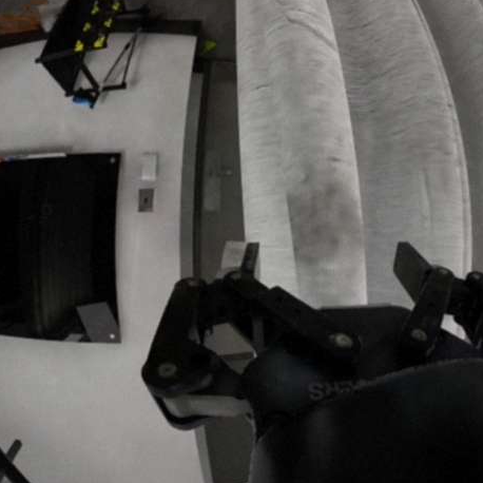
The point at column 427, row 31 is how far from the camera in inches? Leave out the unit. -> 8.0
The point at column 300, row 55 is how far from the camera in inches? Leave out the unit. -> 5.7
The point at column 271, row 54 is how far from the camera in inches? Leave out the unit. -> 6.1
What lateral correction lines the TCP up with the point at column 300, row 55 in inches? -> left by 0.7
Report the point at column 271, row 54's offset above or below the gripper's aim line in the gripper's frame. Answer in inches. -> up by 5.1
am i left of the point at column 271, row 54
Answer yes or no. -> No.
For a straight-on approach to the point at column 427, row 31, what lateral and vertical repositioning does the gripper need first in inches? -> right by 5.5; up by 8.4
